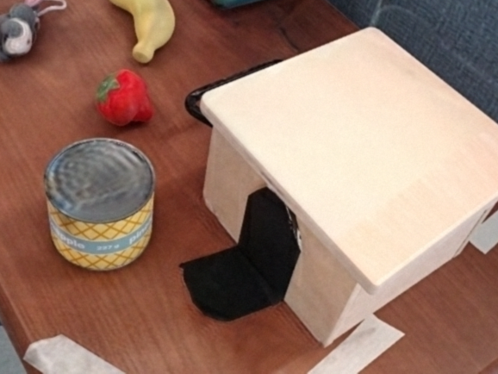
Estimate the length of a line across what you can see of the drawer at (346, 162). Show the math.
Physical size ≈ 21.0 cm
Endpoints: (183, 277), (453, 88)
Apparent size = √((453 − 183)² + (277 − 88)²) = 330 px
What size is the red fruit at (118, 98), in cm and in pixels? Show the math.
Physical size ≈ 3.8 cm
Endpoints: (96, 105), (147, 91)
Apparent size = √((147 − 96)² + (105 − 91)²) = 53 px
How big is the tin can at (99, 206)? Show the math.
Physical size ≈ 8.3 cm
Endpoints: (99, 137), (99, 270)
Apparent size = 270 − 137 = 133 px
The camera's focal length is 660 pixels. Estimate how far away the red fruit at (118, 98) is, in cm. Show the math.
Distance from the camera = focal length × physical size / apparent size = 660 × 3.8 / 53 = 47.3 cm
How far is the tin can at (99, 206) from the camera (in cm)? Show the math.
Distance from the camera = focal length × physical size / apparent size = 660 × 8.3 / 133 = 41.2 cm
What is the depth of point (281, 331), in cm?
40.5
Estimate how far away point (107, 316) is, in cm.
39.5
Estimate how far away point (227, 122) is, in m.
0.37
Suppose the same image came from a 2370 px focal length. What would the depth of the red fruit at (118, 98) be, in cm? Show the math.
Distance from the camera = focal length × physical size / apparent size = 2370 × 3.8 / 53 = 169.9 cm
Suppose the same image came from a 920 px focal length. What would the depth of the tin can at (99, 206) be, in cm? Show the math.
Distance from the camera = focal length × physical size / apparent size = 920 × 8.3 / 133 = 57.4 cm
